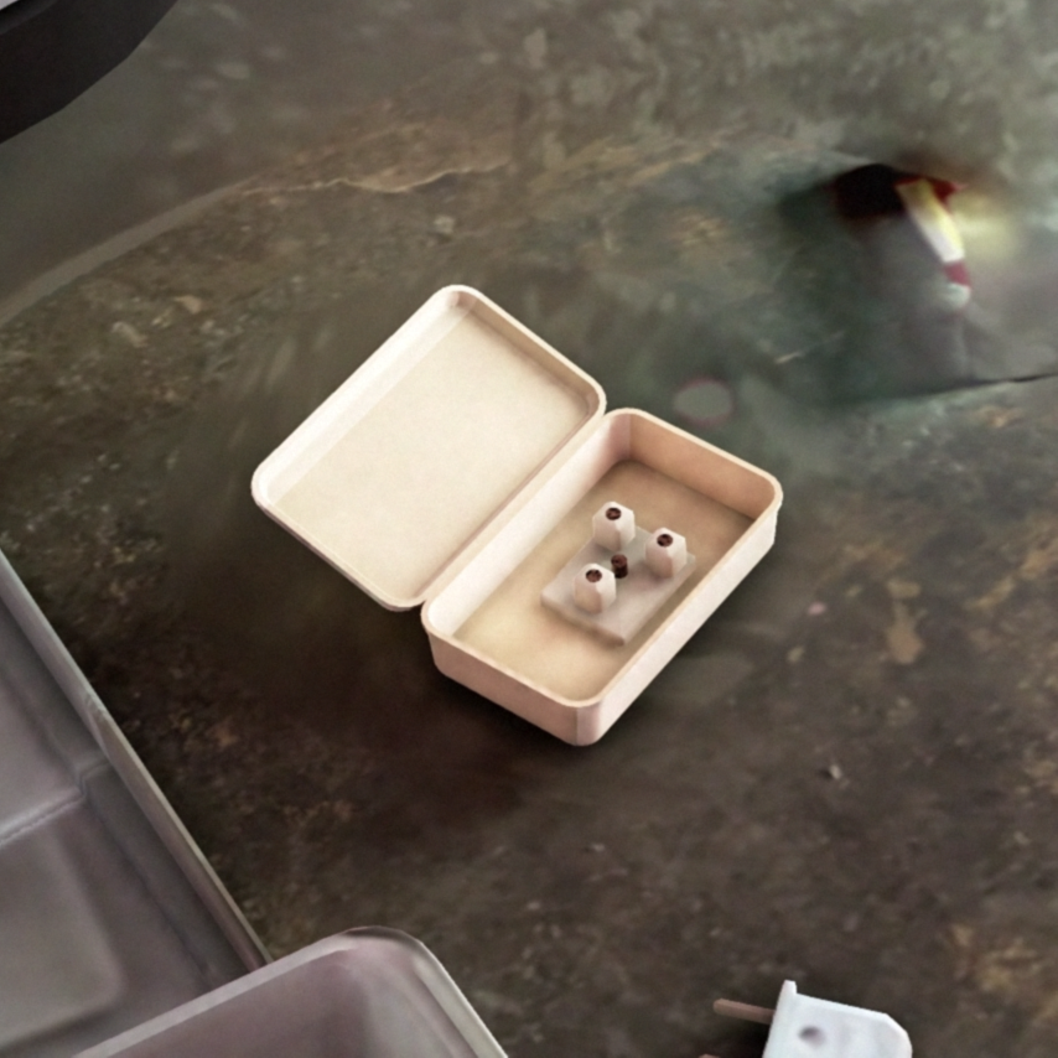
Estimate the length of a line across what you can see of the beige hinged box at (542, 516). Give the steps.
Real size ≈ 12.7 cm
Edges: (368, 359), (684, 644)
Size in the image = √((684 - 368)² + (644 - 359)²) = 426 px
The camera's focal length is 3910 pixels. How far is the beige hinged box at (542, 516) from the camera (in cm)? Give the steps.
Distance from the camera = focal length × real size / size in the image = 3910 × 12.7 / 426 = 116.6 cm
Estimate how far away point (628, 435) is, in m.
1.143
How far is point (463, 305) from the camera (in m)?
1.154
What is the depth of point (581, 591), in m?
1.102
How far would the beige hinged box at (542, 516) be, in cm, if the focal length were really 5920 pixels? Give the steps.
Distance from the camera = focal length × real size / size in the image = 5920 × 12.7 / 426 = 176.5 cm
